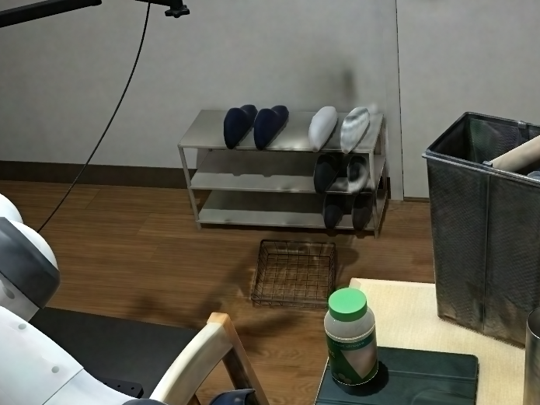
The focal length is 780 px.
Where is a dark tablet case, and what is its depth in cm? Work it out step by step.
Position in the image: (440, 395)
Edge pixels: (320, 385), (473, 403)
Span in pixels = √((473 - 320)² + (403 - 385)²) = 154 px
Physical span ≈ 25.2 cm
Distance = focal length · physical span / span in pixels = 780 · 25.2 / 154 = 127.6 cm
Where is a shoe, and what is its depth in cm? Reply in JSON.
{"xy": [329, 210], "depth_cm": 285.6}
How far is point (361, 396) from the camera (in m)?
1.263
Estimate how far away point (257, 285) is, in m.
2.730
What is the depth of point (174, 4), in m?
1.429
